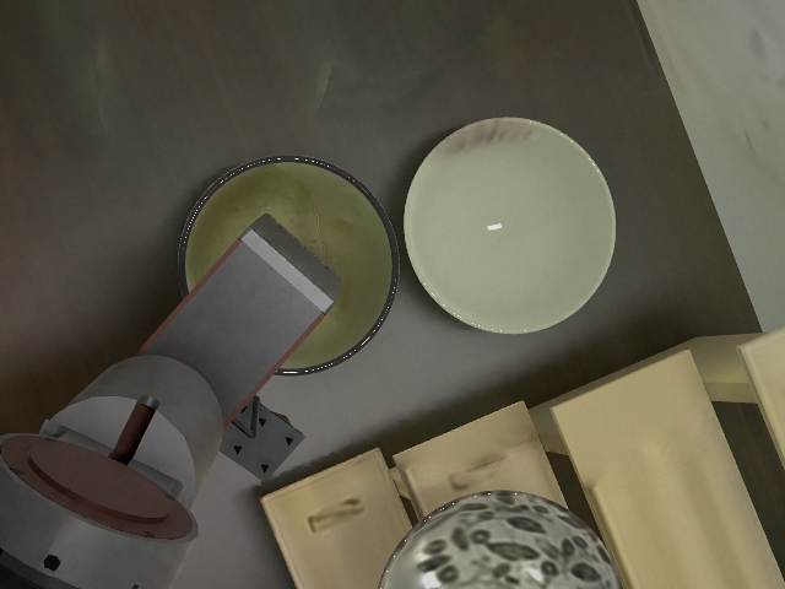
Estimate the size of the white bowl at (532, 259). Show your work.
Physical size ≈ 11.4 cm
Edges: (509, 117), (509, 333)
Size in pixels = 333 - 117 = 216 px
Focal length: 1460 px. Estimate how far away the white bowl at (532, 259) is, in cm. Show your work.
Distance from the camera = focal length · physical size / size in pixels = 1460 · 11.4 / 216 = 77.1 cm
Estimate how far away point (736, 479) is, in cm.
66.2
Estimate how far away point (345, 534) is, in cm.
75.2
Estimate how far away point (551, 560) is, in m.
0.683
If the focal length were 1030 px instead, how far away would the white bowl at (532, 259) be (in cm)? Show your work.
Distance from the camera = focal length · physical size / size in pixels = 1030 · 11.4 / 216 = 54.4 cm
